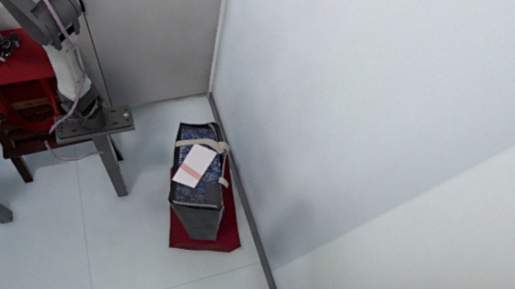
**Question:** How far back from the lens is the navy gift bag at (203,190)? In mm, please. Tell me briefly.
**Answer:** Close to 1104 mm.

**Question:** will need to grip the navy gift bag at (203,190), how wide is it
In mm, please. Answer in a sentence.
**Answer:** I'd estimate 178 mm.

